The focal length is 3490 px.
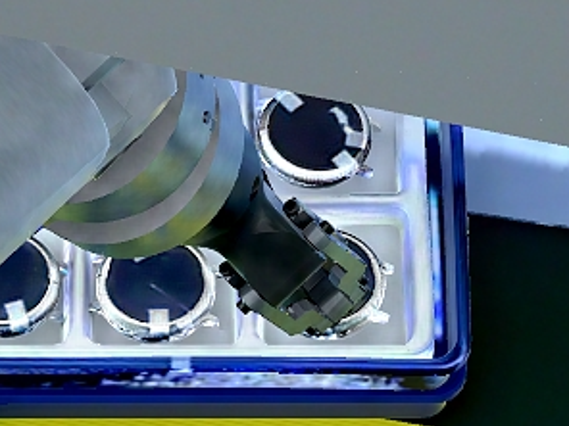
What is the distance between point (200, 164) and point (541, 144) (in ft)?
1.18

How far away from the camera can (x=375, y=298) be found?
1318mm

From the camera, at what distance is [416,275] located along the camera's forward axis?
1.33 metres

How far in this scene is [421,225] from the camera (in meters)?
1.34

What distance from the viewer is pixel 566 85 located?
1.832 ft

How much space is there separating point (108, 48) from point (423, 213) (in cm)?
77.8

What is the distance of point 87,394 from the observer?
131.9cm

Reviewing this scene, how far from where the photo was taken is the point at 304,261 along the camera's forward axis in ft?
3.86

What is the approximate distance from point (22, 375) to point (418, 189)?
169 millimetres

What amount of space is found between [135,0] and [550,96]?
0.07 meters

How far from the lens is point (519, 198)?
1408 millimetres

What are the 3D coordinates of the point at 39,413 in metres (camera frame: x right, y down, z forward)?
(-0.094, 0.077, 1.339)

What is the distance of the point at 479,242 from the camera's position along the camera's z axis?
4.589 feet

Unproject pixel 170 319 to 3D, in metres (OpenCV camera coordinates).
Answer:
(-0.043, 0.040, 1.308)
